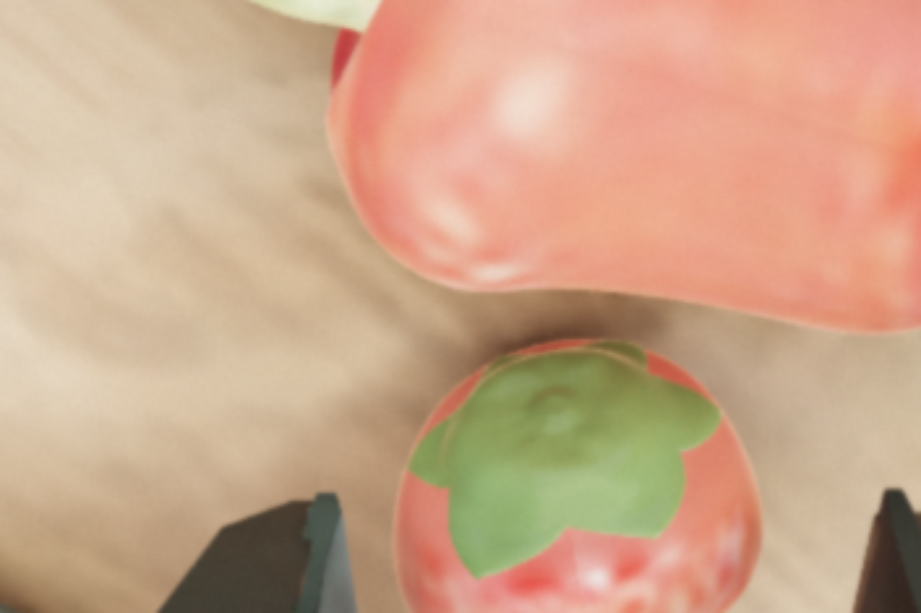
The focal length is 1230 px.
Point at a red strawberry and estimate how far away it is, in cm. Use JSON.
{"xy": [637, 468], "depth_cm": 12.3}
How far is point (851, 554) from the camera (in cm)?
16.6
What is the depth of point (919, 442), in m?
0.159
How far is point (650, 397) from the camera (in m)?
0.129
